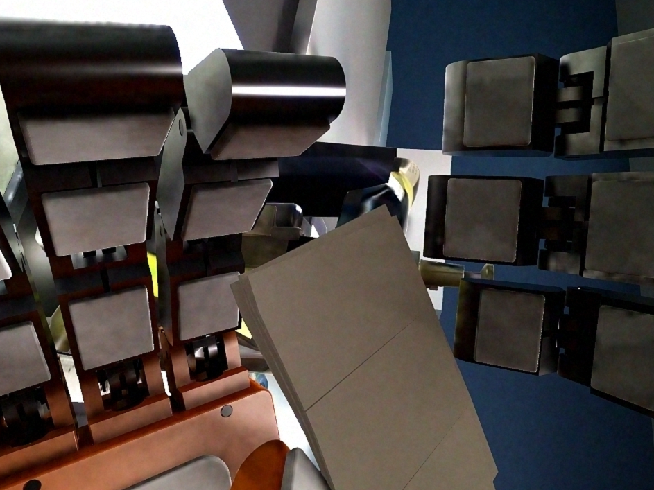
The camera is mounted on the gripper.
Operator: Compute the norm of the vector from the spot at pixel (x=454, y=115) to the spot at pixel (x=449, y=358). [inches] Round it.
Robot: 3 in
Operator: the depth at the spot at pixel (x=209, y=229)? [inches] Round it.
Robot: 6 in
Operator: Depth to the spot at pixel (x=447, y=427), please. [inches] Round it.
Robot: 6 in
